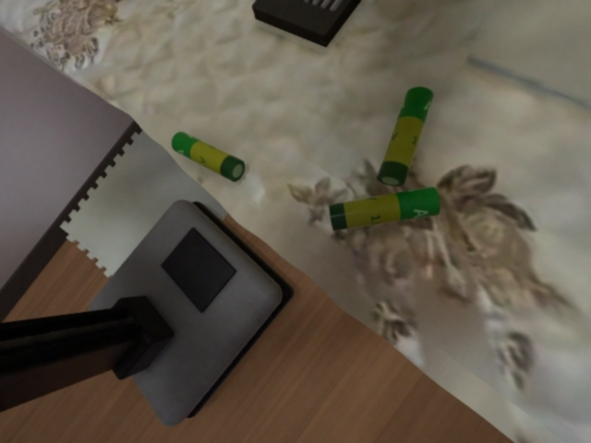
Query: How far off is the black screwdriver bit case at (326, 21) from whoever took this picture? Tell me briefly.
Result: About 15.0 centimeters from the camera.
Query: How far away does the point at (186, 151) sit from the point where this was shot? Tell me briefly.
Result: Its depth is about 15.0 centimeters.
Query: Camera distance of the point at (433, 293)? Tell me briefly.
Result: 11.3 centimeters, roughly.
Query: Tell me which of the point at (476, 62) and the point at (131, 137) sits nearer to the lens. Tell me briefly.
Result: The point at (476, 62), by the look of it.
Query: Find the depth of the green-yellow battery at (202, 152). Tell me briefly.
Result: The camera is 14.5 centimeters from the green-yellow battery at (202, 152).
